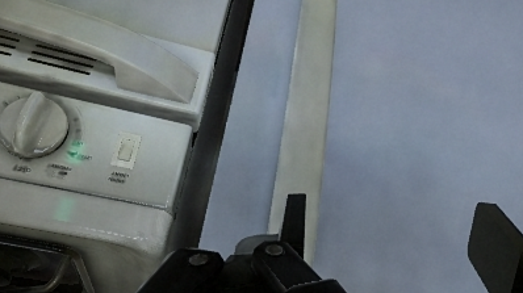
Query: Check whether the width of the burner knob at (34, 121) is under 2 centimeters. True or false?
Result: False.
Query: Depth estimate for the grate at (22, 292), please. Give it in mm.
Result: 406 millimeters.
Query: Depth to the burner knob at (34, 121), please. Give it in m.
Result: 0.362 meters.
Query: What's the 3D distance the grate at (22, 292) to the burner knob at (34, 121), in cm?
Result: 15.3 centimeters.
